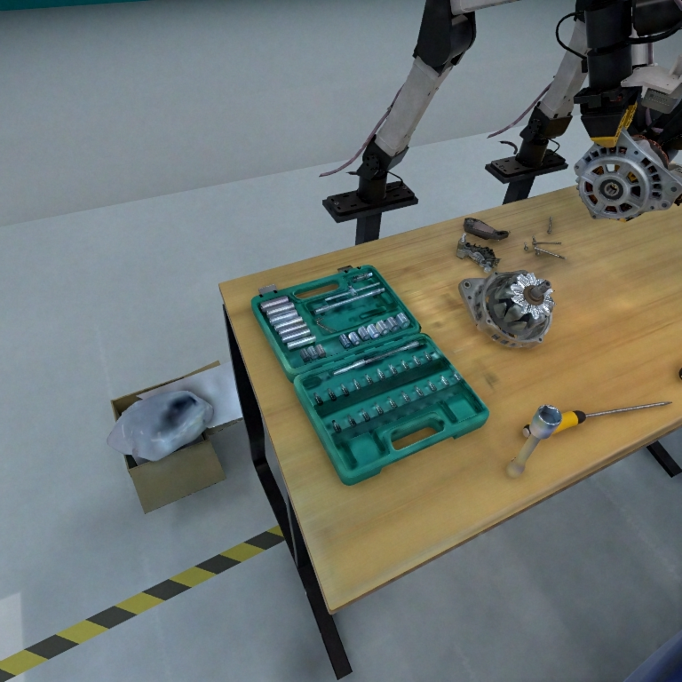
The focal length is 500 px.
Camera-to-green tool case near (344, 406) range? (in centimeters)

about 77.3 centimetres

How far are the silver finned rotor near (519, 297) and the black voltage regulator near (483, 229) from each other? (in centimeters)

about 31.2 centimetres

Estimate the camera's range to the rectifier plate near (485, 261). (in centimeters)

about 101.9 centimetres

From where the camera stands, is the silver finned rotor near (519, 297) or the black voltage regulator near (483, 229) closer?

the silver finned rotor

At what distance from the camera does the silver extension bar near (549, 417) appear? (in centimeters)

about 61.9 centimetres

